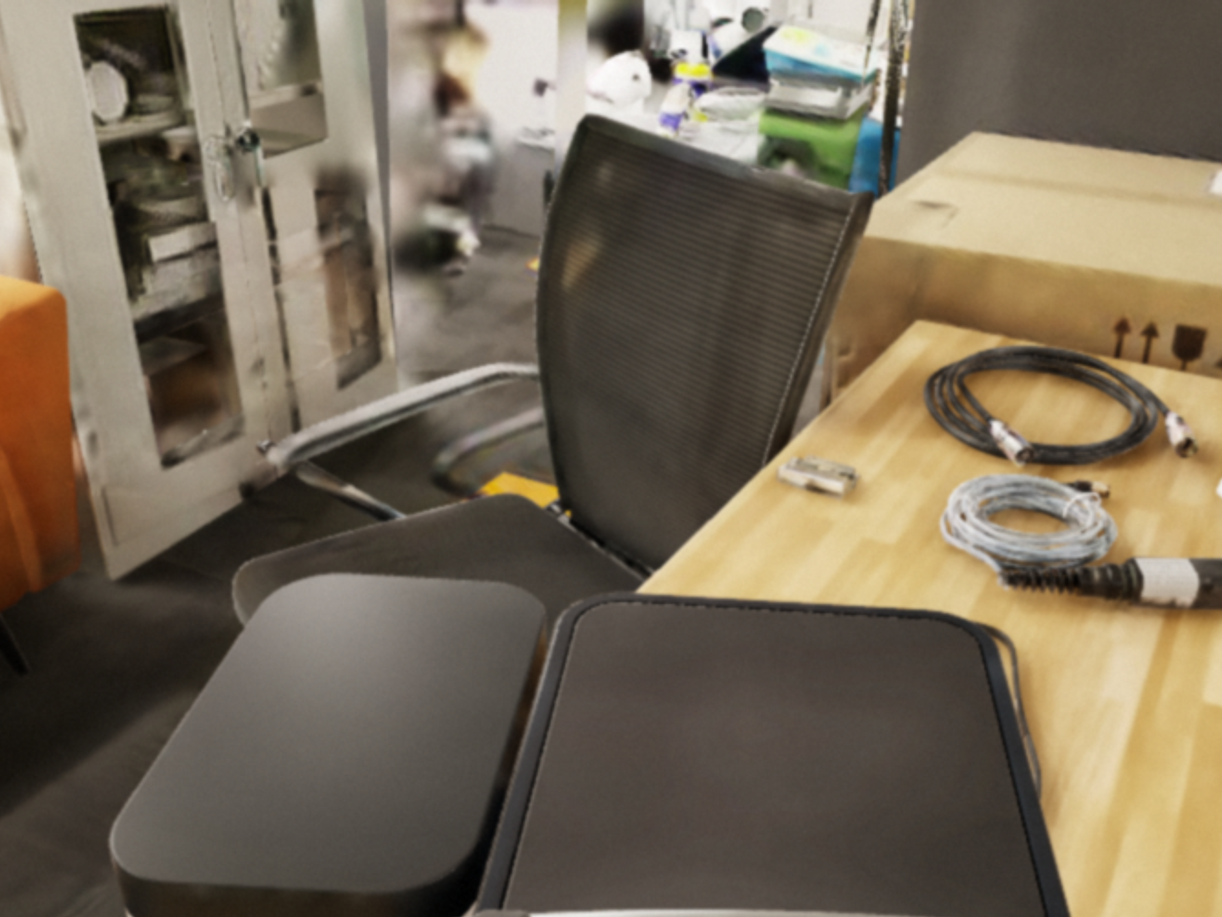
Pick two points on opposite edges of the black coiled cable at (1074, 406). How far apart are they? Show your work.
True size ≈ 24.8 cm
Opposite edges: (925, 406), (1166, 406)
Apparent size = 1166 - 925 = 241 px
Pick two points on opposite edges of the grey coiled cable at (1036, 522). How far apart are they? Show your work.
True size ≈ 13.8 cm
Opposite edges: (949, 522), (1115, 522)
Apparent size = 1115 - 949 = 166 px
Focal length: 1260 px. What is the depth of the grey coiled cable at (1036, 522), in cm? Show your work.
Distance from the camera = focal length * true size / apparent size = 1260 * 13.8 / 166 = 104.7 cm
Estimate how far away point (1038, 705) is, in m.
0.836
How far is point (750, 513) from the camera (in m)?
1.048
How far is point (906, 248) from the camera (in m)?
1.516
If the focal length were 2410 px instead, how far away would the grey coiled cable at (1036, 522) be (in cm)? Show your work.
Distance from the camera = focal length * true size / apparent size = 2410 * 13.8 / 166 = 200.3 cm
